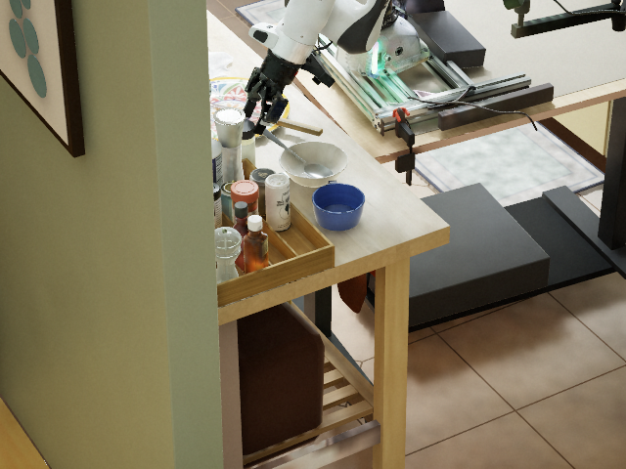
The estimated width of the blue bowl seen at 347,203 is 0.1 m.
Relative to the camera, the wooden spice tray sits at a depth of 3.6 m.
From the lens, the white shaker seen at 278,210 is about 3.7 m away.
